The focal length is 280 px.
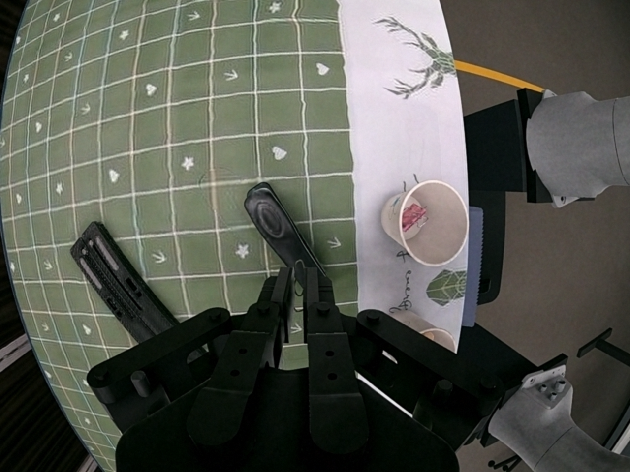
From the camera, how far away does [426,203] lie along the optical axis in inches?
11.54

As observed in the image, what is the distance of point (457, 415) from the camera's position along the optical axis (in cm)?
6.1

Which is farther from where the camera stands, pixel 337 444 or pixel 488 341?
pixel 488 341

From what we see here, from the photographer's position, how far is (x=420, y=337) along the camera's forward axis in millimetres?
86

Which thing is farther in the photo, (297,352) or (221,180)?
(297,352)

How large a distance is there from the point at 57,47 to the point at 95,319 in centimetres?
39.9

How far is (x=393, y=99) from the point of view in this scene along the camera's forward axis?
0.946ft

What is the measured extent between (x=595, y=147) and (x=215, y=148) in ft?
1.443

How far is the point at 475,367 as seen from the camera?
69 mm

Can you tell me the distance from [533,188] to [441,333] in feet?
0.826

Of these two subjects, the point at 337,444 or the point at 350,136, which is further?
the point at 350,136

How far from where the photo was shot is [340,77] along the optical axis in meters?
0.278

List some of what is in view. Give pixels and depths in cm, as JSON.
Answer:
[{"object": "pink binder clip", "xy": [410, 215], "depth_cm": 29.7}, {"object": "paper cup", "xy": [445, 240], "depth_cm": 26.3}, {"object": "black folding stand", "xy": [142, 305], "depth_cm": 27.6}, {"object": "black stapler", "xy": [288, 240], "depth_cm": 24.7}]

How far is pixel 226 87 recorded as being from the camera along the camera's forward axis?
0.873 ft

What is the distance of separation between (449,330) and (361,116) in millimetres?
299

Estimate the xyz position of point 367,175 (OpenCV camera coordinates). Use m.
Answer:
(0.058, -0.066, 0.300)

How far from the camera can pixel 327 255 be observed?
0.308 metres

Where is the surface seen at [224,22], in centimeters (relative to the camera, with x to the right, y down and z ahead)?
(-10.5, -24.9, 25.2)
